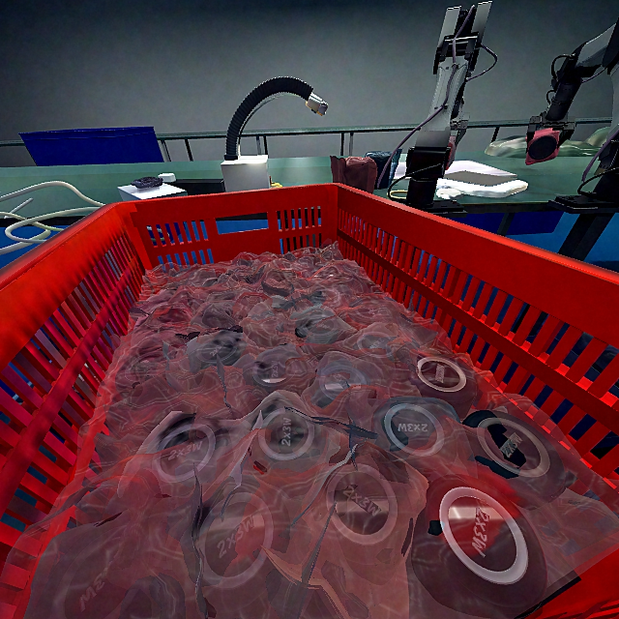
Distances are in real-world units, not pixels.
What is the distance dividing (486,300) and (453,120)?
0.948 m

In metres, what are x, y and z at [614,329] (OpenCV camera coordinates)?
(0.225, 0.015, 0.192)

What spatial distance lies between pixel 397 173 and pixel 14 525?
1.760 meters

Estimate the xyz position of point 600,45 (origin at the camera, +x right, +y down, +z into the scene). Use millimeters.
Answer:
(797, -723, 715)

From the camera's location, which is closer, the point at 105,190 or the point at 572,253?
the point at 572,253

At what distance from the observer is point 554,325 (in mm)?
229

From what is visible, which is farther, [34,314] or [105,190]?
[105,190]

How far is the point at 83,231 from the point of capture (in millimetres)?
346

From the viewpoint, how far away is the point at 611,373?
199 millimetres

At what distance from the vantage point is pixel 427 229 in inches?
13.69

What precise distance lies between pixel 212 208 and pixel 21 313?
1.262 feet

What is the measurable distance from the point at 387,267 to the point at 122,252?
1.508ft

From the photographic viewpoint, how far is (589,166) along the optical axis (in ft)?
1.907

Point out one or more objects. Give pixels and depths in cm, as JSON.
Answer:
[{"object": "translucent packet", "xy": [309, 451], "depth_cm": 22.8}, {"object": "red plastic crate", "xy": [500, 528], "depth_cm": 17.1}]

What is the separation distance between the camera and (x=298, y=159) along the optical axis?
1524 millimetres

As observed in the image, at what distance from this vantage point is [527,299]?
0.246 metres

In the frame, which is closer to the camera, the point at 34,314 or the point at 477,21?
the point at 34,314

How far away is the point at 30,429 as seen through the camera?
0.203 metres
